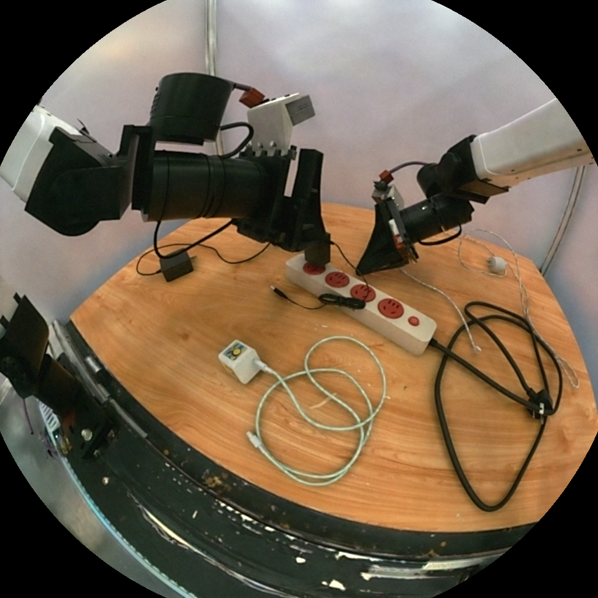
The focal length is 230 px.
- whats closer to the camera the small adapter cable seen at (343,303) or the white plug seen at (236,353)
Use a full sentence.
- Of the small adapter cable seen at (343,303) and the white plug seen at (236,353), the lower depth value goes to the white plug.
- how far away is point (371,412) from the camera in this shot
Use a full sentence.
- The distance between the lens and point (371,412) is 20 cm.
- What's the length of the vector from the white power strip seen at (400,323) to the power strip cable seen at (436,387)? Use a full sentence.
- distance from the white power strip seen at (400,323) to the power strip cable seen at (436,387) is roughly 9 cm
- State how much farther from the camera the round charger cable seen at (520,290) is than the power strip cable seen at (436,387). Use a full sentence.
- In this image, the round charger cable seen at (520,290) is behind the power strip cable seen at (436,387) by roughly 8 cm.
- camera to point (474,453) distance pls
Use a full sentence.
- Point (474,453) appears at a camera distance of 15 cm.
